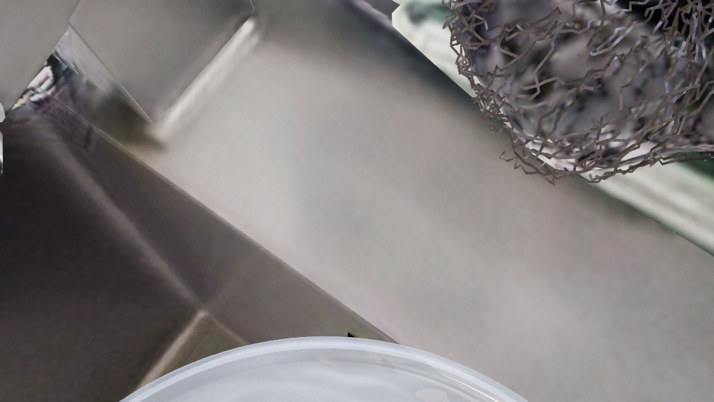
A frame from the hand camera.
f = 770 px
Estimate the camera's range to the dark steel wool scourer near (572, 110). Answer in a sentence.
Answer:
The estimated depth of the dark steel wool scourer near (572, 110) from the camera is 151 mm.
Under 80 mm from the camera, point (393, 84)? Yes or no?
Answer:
no
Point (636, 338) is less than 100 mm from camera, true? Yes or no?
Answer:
no
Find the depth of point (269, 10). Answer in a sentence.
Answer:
In camera coordinates, point (269, 10) has a depth of 213 mm.
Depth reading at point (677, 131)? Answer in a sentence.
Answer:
In camera coordinates, point (677, 131) has a depth of 152 mm.
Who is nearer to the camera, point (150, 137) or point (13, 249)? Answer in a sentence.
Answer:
Between point (150, 137) and point (13, 249), the one that comes first in depth is point (150, 137).
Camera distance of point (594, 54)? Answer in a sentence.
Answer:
The range from the camera to point (594, 54) is 147 mm.
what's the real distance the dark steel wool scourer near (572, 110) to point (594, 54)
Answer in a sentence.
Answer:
As the crow flies, the dark steel wool scourer near (572, 110) to point (594, 54) is 11 mm.
